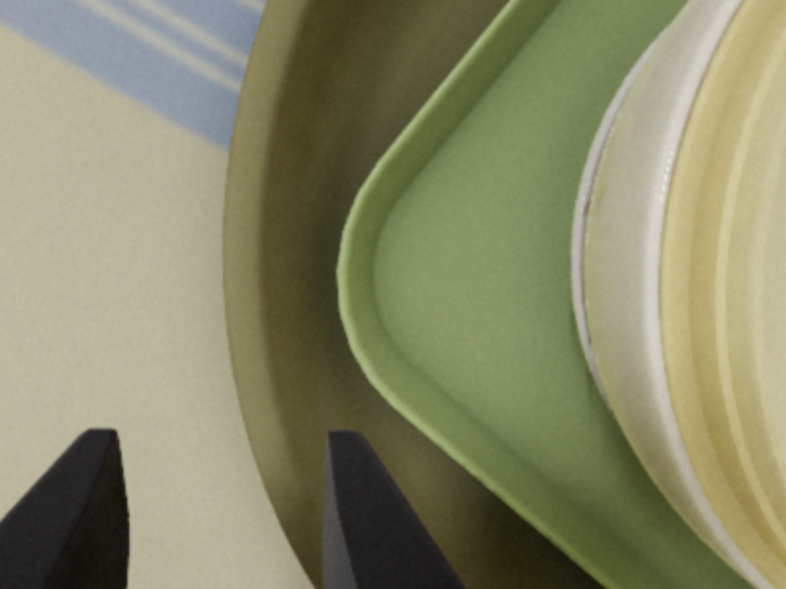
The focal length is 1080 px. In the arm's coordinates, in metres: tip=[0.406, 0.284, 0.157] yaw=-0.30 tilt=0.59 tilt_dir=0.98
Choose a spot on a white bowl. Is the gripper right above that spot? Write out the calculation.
White bowl: pixel (705, 24)
Spot straight below the gripper: (145, 362)
Offset right in the image ≈ 0.066 m
Offset up in the image ≈ 0.050 m
Image right, in the arm's axes = (cos(yaw), sin(yaw)) = (cos(-0.30), sin(-0.30)) = (0.955, -0.296)
Image up, in the arm's axes = (-sin(yaw), cos(yaw)) = (0.296, 0.955)
Move = offset right · image right + offset up · image up = 0.066 · (0.955, -0.296) + 0.050 · (0.296, 0.955) = (0.078, 0.028) m
New position = tip + move = (0.406, 0.284) + (0.078, 0.028) = (0.484, 0.312) m
Length of the move = √(0.078² + 0.028²) = 0.083 m
Lined up (within 0.02 m)? 0.083 ≥ 0.02, so no
